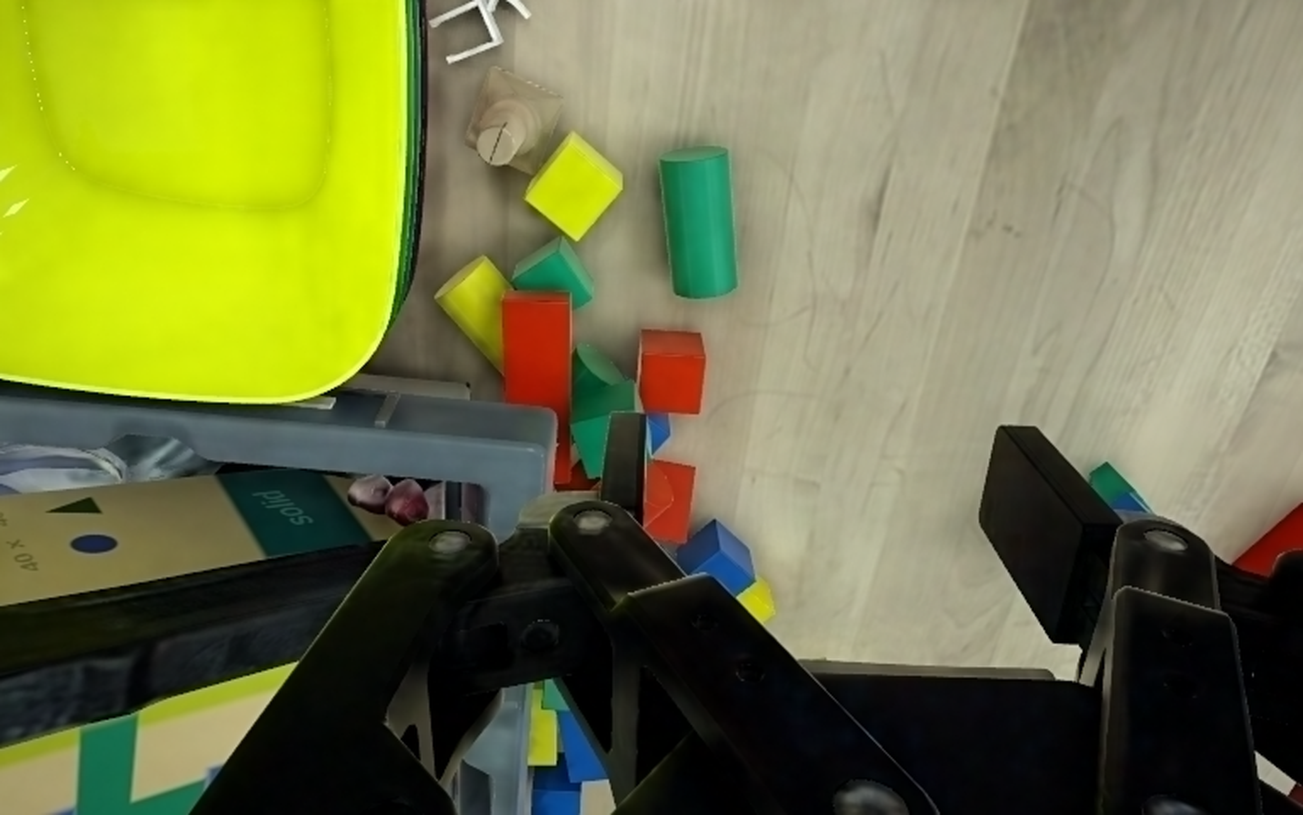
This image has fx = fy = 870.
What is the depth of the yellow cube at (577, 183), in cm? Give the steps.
True size ≈ 3.5 cm
Edge pixels: (548, 218), (600, 156)
Size in pixels = √((600 - 548)² + (218 - 156)²) = 81 px
Distance = focal length · true size / size in pixels = 870 · 3.5 / 81 = 37.6 cm
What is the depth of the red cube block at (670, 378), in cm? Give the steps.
True size ≈ 3.9 cm
Edge pixels: (668, 412), (673, 331)
Size in pixels = √((673 - 668)² + (412 - 331)²) = 81 px
Distance = focal length · true size / size in pixels = 870 · 3.9 / 81 = 41.9 cm
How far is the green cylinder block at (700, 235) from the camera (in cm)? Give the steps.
True size ≈ 6.4 cm
Edge pixels: (692, 147), (707, 298)
Size in pixels = √((707 - 692)² + (298 - 147)²) = 152 px
Distance = focal length · true size / size in pixels = 870 · 6.4 / 152 = 36.6 cm
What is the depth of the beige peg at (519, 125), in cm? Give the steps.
True size ≈ 3.3 cm
Edge pixels: (475, 108), (549, 137)
Size in pixels = √((549 - 475)² + (137 - 108)²) = 79 px
Distance = focal length · true size / size in pixels = 870 · 3.3 / 79 = 36.3 cm
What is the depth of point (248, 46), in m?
0.318
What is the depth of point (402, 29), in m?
0.244
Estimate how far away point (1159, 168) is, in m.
0.391
